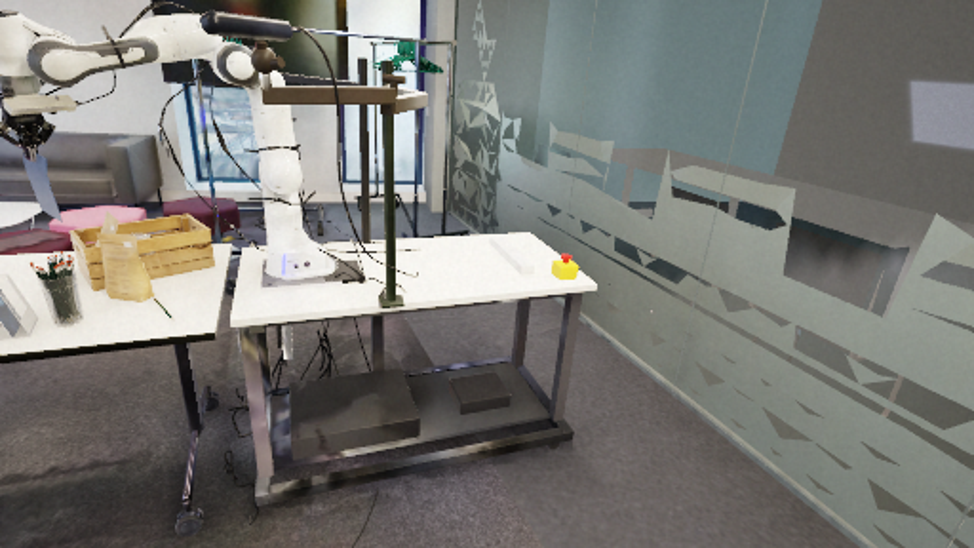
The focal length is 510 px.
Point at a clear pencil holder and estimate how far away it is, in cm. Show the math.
Location: (59, 309)
Endpoints: (57, 279), (66, 327)
Apparent span = sqrt((66 - 57)^2 + (327 - 279)^2) = 49 px
Real span ≈ 13.4 cm
Depth = focal length * real span / apparent span = 510 * 13.4 / 49 = 139.5 cm
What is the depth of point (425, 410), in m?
2.18
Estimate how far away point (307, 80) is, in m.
2.03
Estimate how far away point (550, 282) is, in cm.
184.7
